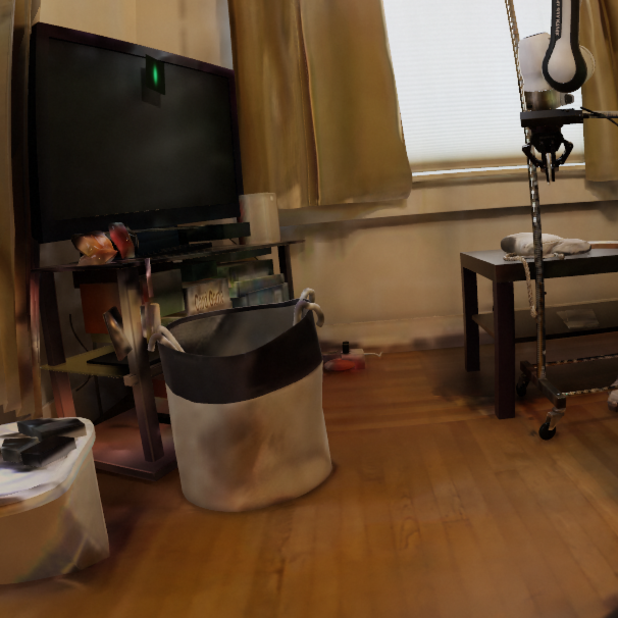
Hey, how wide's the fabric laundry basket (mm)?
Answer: 347 mm.
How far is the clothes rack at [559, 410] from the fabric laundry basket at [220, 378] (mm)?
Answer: 858 mm.
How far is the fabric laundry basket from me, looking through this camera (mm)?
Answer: 1018 mm.
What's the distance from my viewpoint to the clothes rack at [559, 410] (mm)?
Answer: 1245 mm.
